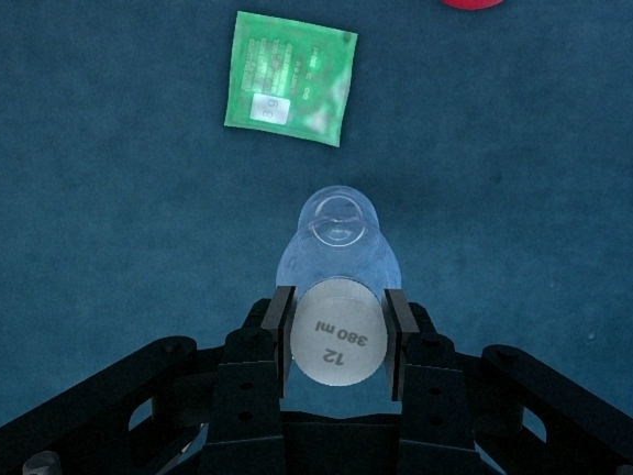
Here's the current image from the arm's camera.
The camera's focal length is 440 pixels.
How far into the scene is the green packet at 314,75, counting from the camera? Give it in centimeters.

35.1

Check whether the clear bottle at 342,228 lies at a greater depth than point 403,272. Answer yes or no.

no

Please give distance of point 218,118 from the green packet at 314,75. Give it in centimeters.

8.9

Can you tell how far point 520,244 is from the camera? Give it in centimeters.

38.4

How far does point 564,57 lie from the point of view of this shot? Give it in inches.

13.5

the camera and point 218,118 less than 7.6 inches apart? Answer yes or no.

no

